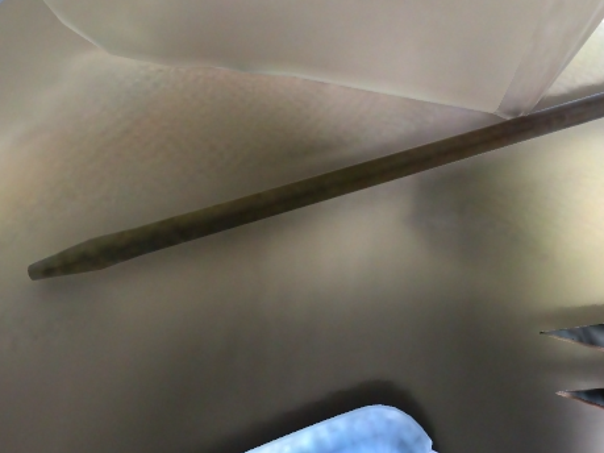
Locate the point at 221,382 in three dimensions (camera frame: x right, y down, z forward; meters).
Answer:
(-0.014, 0.027, 0.075)

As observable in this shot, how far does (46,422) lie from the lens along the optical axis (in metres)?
0.071

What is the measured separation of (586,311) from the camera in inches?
3.23

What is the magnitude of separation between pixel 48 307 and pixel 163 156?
0.038m

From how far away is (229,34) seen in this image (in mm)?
88

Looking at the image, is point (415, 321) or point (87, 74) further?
point (87, 74)

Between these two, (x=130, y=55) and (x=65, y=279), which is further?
(x=130, y=55)

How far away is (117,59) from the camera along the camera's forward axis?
108mm

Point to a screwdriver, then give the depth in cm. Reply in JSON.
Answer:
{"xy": [505, 136], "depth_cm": 9.0}

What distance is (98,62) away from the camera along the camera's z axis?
10.8 centimetres

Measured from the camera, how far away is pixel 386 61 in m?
0.085

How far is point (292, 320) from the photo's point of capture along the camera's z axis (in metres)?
0.080

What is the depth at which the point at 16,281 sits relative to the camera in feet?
0.267

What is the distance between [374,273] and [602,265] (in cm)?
4.6

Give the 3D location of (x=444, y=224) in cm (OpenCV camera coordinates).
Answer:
(3.0, -0.1, 8.9)

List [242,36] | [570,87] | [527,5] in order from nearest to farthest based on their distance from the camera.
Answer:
[527,5] → [242,36] → [570,87]

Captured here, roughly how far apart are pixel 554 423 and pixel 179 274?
0.071 meters

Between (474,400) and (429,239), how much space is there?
0.030m
